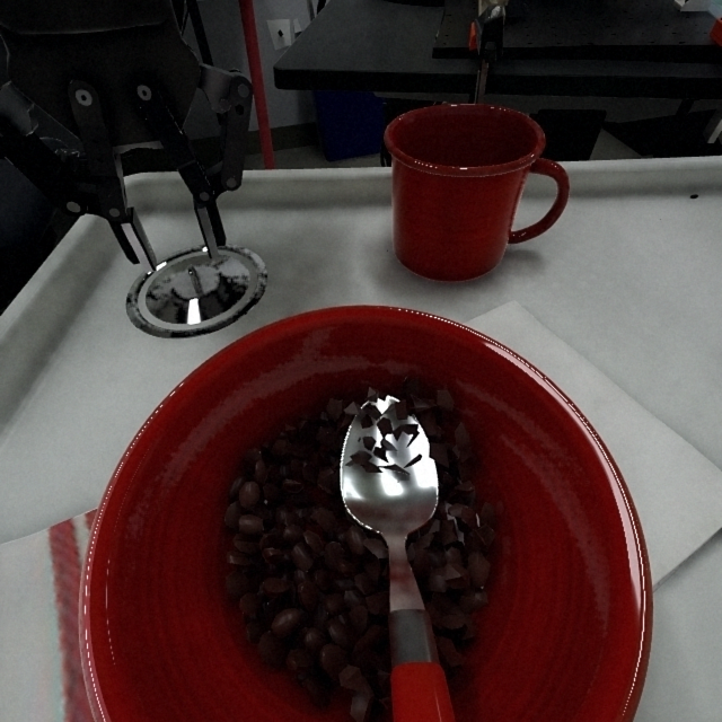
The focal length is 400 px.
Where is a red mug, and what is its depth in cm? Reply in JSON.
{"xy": [475, 182], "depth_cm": 21.0}
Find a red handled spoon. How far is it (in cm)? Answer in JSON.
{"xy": [424, 689], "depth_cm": 9.6}
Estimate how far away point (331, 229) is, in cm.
31.5
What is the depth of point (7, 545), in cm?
16.2
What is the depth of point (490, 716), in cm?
11.1
